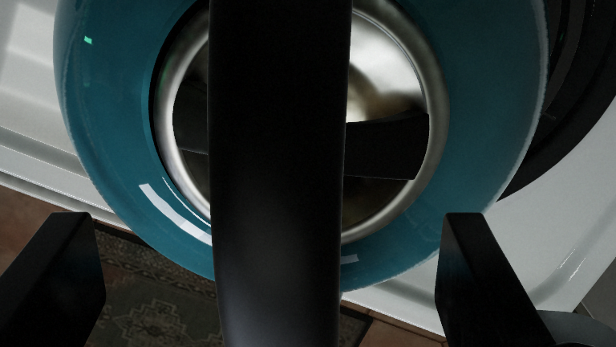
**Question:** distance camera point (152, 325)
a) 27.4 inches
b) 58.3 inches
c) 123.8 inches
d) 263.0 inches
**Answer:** b

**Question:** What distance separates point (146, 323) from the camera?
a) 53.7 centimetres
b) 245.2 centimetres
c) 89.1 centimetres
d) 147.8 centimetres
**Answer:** d

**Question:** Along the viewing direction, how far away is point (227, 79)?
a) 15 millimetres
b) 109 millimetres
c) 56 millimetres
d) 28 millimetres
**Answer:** b

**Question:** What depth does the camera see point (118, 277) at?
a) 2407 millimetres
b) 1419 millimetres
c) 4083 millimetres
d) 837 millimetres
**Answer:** b

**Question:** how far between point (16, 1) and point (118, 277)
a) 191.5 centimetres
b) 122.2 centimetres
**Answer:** b

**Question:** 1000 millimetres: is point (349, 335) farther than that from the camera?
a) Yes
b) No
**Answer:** a

